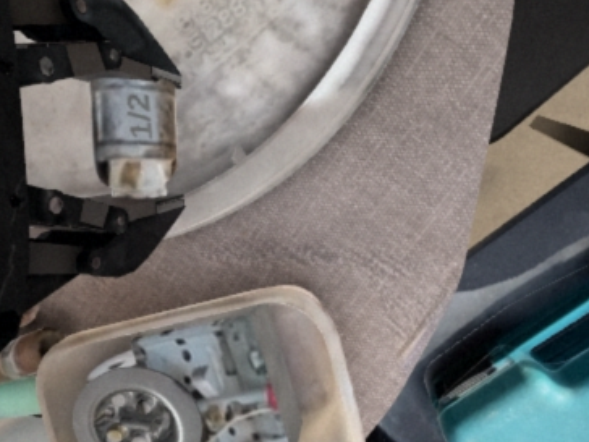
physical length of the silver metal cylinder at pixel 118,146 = 4.3 cm
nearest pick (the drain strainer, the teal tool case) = The drain strainer
